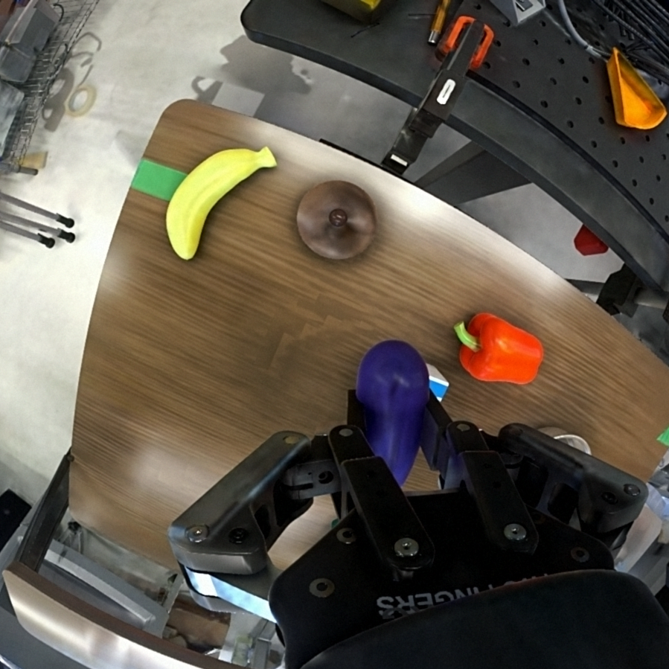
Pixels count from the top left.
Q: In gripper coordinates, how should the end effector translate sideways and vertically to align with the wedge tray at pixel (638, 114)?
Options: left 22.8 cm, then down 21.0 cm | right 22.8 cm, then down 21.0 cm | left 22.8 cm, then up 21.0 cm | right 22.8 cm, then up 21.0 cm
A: right 22.8 cm, then up 21.0 cm
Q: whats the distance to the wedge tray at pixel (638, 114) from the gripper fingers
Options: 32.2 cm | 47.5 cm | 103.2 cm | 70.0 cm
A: 32.2 cm
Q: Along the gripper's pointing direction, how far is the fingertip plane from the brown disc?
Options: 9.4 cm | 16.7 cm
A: 9.4 cm
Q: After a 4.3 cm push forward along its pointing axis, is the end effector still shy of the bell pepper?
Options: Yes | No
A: Yes
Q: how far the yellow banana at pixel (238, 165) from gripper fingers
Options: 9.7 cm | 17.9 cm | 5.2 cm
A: 17.9 cm
